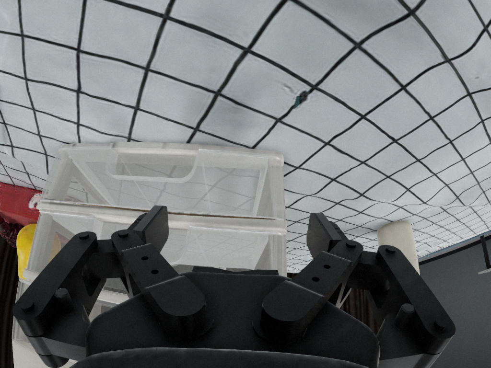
- forward reach from the gripper tips to point (86, 84): 13 millimetres
- axial distance tip to point (17, 155): 64 millimetres
- point (288, 143) left-right relation to gripper: Right
- Up/down to aim the gripper at point (17, 155) (camera frame): Up
- point (17, 155) left or right of hand: Left
- left-right and up-down from the tool axis to point (86, 84): Left by 106 millimetres / up by 92 millimetres
